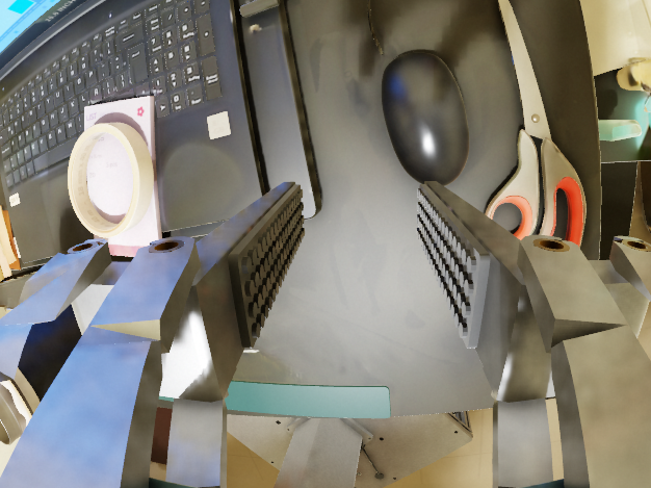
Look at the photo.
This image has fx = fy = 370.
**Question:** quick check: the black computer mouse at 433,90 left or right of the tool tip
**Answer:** right

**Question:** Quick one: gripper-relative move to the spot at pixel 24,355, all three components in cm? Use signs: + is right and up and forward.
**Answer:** -24.0, -9.9, 1.3

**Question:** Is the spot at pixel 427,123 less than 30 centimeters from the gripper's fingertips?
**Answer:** yes

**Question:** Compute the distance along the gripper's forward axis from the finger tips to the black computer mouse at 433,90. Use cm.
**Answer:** 12.4

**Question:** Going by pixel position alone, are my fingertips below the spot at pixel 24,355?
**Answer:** no

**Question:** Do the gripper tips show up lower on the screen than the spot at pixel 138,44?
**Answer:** yes

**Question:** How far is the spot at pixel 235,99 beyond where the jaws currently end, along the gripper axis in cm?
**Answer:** 13.9

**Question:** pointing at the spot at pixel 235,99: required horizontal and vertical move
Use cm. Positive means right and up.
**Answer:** -9.2, 5.2

